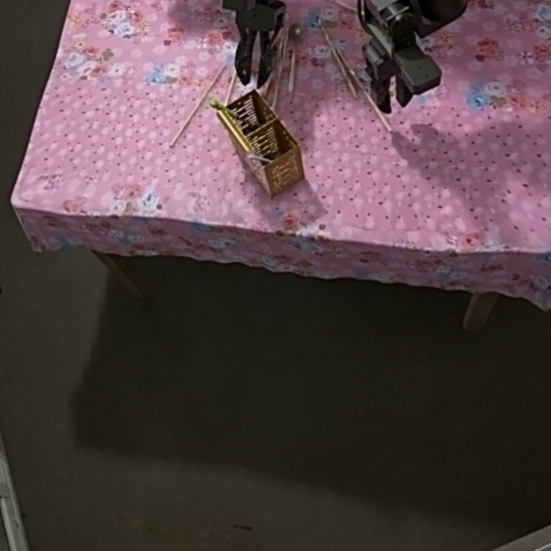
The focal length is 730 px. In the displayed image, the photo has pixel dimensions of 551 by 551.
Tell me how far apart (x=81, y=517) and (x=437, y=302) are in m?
1.114

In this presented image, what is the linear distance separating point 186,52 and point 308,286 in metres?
0.821

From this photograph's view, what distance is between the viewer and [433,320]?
2048 millimetres

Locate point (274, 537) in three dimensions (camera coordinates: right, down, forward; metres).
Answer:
(-0.011, 0.649, 1.916)

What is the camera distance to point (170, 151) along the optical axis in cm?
146.4

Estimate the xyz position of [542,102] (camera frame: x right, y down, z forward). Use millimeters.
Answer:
(495, -325, 1406)

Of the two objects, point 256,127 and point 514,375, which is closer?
point 256,127

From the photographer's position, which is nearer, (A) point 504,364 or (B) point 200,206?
(B) point 200,206

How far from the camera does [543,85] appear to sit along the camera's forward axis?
141.7cm

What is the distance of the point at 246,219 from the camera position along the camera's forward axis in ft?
4.576

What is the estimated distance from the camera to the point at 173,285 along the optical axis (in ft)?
7.086

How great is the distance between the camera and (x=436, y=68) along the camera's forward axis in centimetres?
114.3

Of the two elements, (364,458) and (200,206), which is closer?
(200,206)

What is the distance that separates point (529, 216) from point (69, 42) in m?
1.034

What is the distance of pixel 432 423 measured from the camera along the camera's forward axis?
1965mm

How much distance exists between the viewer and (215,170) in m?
1.438

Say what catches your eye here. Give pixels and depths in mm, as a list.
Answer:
- perforated utensil holder (246, 145): 1257 mm

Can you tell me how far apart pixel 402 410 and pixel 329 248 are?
736 millimetres
